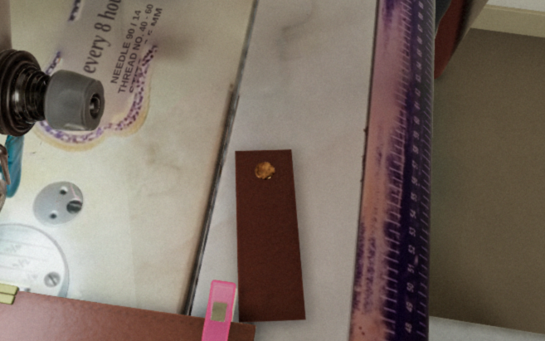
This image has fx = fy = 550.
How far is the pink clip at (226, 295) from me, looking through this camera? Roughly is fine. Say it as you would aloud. Twenty-three centimetres
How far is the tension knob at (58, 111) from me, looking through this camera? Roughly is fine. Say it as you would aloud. Fifteen centimetres
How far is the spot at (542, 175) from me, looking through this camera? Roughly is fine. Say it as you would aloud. One hundred fifteen centimetres
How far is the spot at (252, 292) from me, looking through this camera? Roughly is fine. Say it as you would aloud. Twenty-five centimetres
